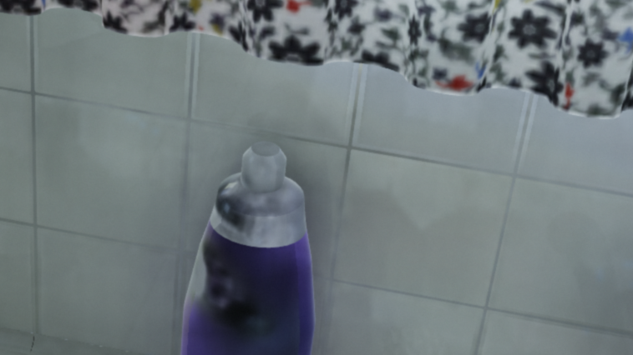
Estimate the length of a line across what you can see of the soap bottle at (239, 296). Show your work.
Real size ≈ 8.6 cm
Edge pixels: (187, 290), (314, 306)
Apparent size = √((314 - 187)² + (306 - 290)²) = 128 px
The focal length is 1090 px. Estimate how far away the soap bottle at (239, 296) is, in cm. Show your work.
Distance = focal length × real size / apparent size = 1090 × 8.6 / 128 = 73.2 cm
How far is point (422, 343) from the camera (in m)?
0.791
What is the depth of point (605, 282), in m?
0.743
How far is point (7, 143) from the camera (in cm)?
77.1
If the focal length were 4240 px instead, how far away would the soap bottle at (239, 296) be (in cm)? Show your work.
Distance = focal length × real size / apparent size = 4240 × 8.6 / 128 = 284.9 cm
